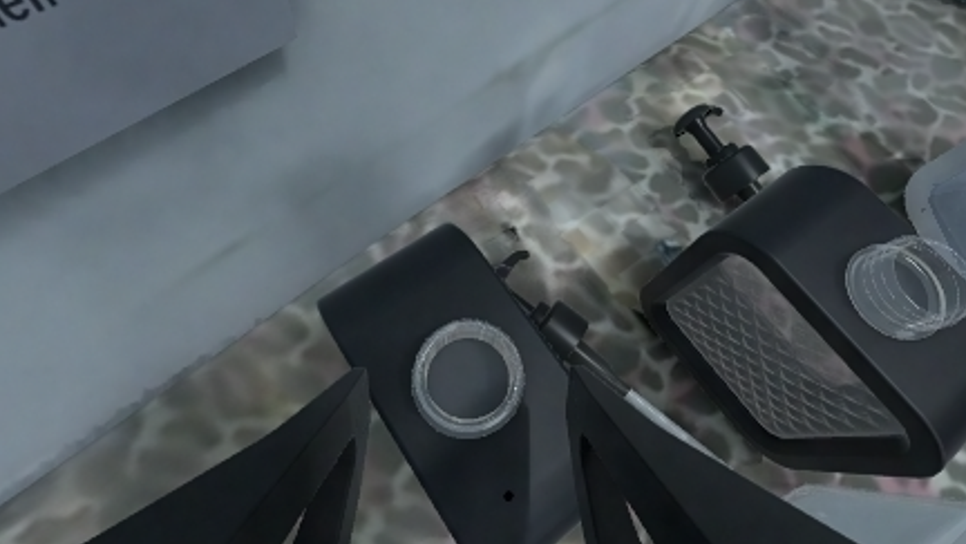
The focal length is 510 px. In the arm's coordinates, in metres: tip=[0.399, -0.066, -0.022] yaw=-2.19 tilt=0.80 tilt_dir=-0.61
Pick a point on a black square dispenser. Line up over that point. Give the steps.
Black square dispenser: at (504, 439)
Going straight down, the gripper lands at: (469, 395)
Offset right in the image ≈ 0.010 m
Offset up in the image ≈ -0.012 m
Image right, in the arm's axes = (cos(yaw), sin(yaw)) = (cos(-2.19), sin(-2.19)) = (-0.580, -0.814)
Image up, in the arm's axes = (-sin(yaw), cos(yaw)) = (0.814, -0.580)
Move = offset right × image right + offset up × image up = 0.010 × (-0.580, -0.814) + (-0.012) × (0.814, -0.580) = (-0.016, -0.001) m
New position = tip + move = (0.399, -0.066) + (-0.016, -0.001) = (0.383, -0.067) m
Length of the move = √((-0.016)² + (-0.001)²) = 0.016 m
Already lined up (within 0.02 m)? 0.016 < 0.02, so yes
